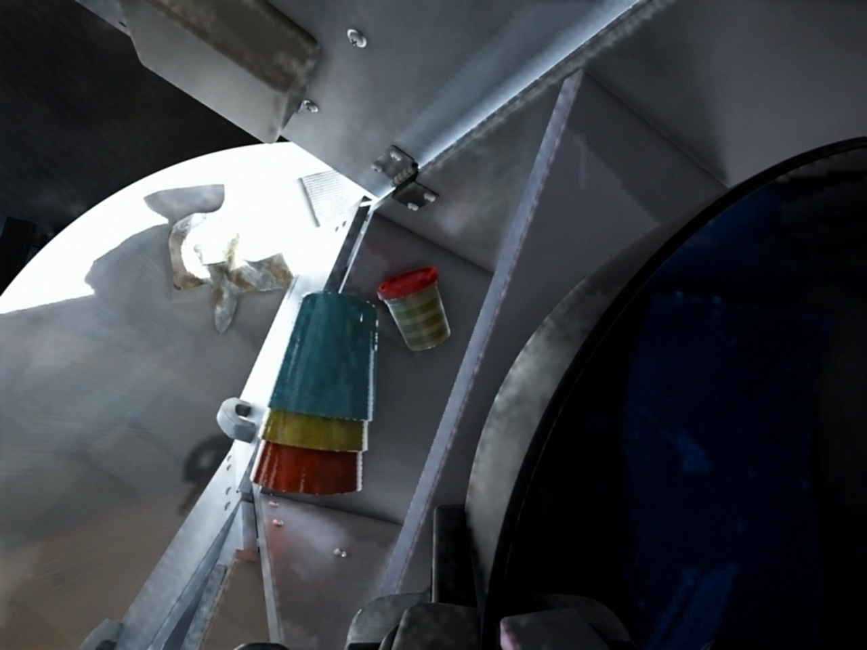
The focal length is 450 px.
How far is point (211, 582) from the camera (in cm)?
31.3
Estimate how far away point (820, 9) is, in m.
0.109
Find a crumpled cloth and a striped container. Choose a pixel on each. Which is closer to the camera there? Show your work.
Crumpled cloth: pixel (226, 250), depth ~ 60.2 cm
Striped container: pixel (418, 317), depth ~ 34.9 cm
Compare the depths: 34.9 < 60.2
Closer: striped container
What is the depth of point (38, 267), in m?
0.571
